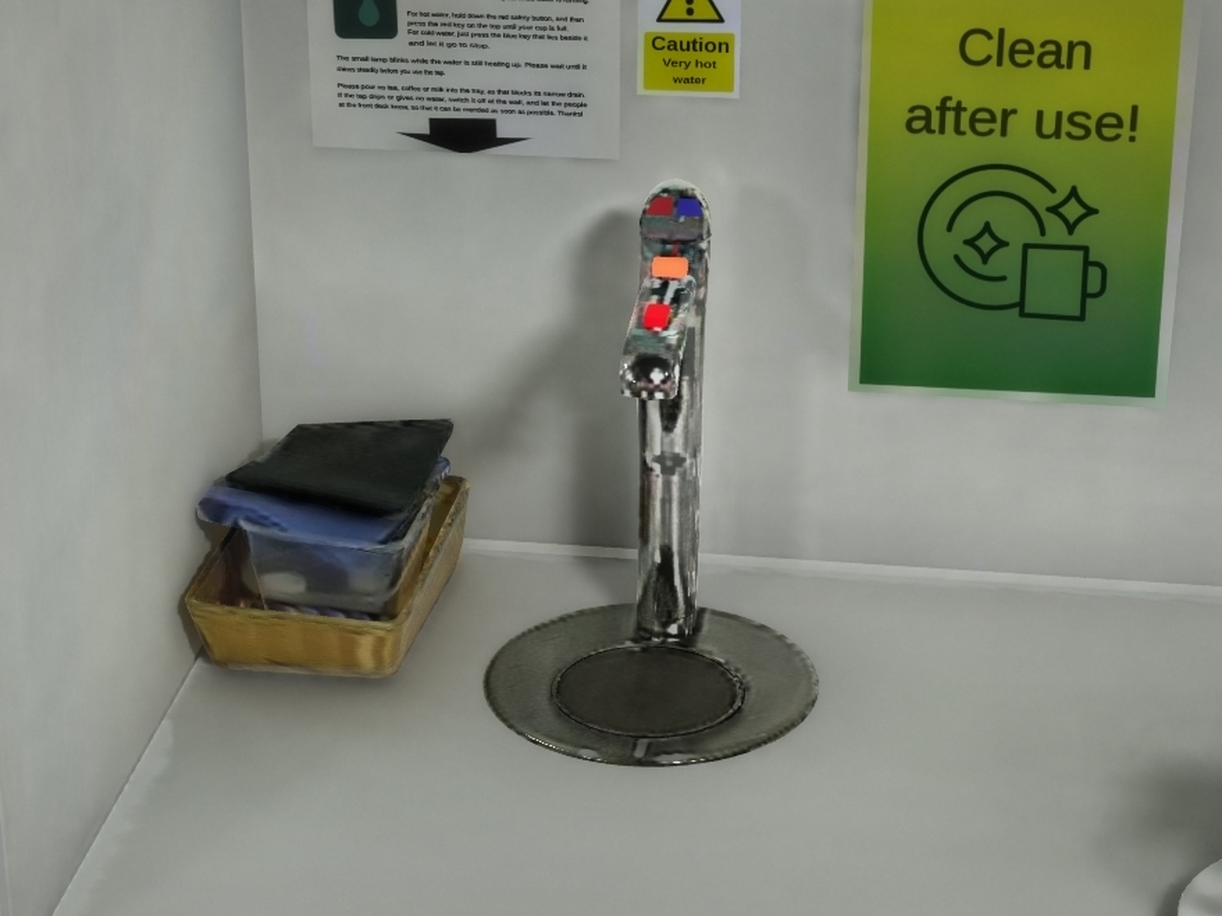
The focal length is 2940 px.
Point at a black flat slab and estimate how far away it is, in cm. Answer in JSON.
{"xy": [380, 453], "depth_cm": 198.6}
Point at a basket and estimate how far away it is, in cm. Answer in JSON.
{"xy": [231, 590], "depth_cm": 198.2}
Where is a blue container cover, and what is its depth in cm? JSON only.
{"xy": [253, 509], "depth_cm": 192.7}
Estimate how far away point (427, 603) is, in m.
1.98
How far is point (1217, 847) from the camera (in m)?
1.74
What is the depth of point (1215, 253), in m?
1.93
